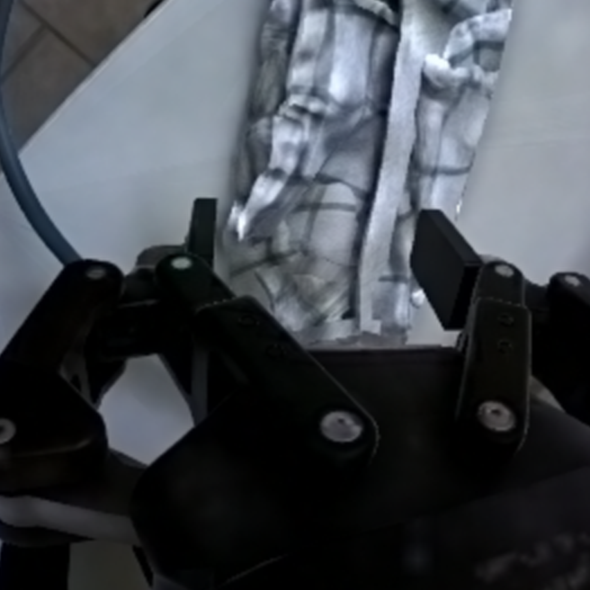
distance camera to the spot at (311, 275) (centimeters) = 26.2
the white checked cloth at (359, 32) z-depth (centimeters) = 18.7
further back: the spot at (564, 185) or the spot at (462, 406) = spot at (564, 185)
